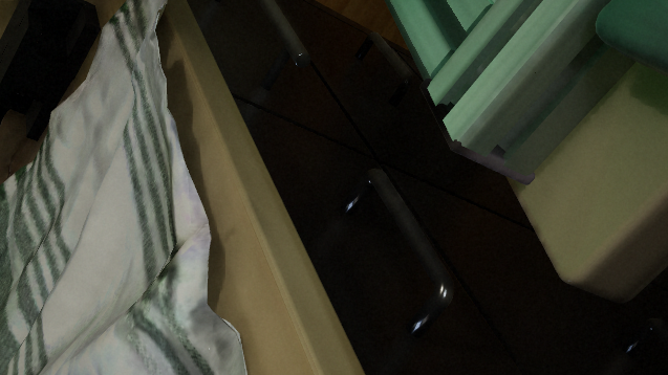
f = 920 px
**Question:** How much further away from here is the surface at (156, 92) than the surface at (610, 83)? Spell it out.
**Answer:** One hundred twenty millimetres.

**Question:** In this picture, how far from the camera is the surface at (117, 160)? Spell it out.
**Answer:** Four hundred sixty-seven millimetres.

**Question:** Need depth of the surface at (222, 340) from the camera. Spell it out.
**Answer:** Three hundred thirty-nine millimetres.

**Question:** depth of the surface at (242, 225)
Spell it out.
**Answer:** Three hundred sixty-eight millimetres.

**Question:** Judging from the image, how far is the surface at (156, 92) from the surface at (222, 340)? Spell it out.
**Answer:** One hundred fifty-four millimetres.

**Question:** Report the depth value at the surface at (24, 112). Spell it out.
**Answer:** Seven hundred millimetres.

